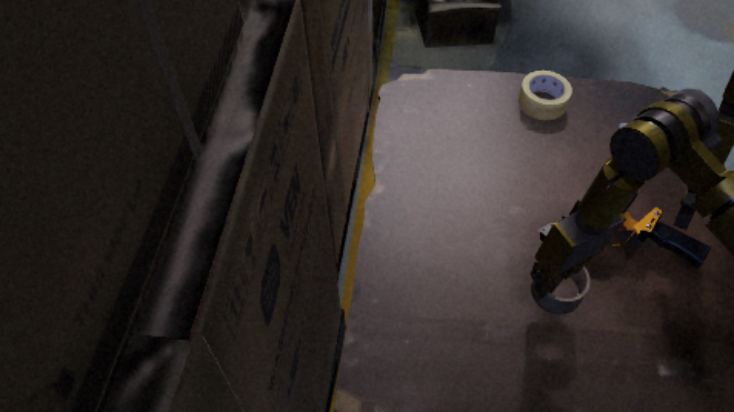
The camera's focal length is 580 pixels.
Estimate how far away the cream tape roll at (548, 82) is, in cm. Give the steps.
Physical size ≈ 10.5 cm
Edge pixels: (521, 87), (567, 103)
Size in the image = sqrt((567 - 521)^2 + (103 - 87)^2) = 49 px
Depth = focal length * physical size / size in the image = 580 * 10.5 / 49 = 124.3 cm
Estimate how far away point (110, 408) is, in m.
0.501
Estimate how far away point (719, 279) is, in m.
1.083
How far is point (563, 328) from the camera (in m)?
1.016
